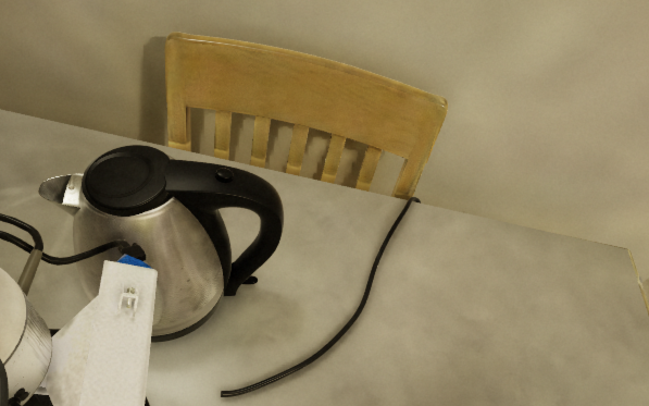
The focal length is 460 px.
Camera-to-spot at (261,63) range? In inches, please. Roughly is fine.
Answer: roughly 27 inches
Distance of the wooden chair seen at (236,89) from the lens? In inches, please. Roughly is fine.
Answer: roughly 28 inches
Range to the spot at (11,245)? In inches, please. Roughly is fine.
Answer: roughly 22 inches
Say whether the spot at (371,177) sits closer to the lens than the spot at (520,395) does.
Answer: nope
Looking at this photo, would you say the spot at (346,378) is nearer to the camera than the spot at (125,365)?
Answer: nope
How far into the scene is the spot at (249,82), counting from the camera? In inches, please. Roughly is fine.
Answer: roughly 28 inches
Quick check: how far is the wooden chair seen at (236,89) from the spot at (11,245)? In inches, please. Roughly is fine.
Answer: roughly 15 inches
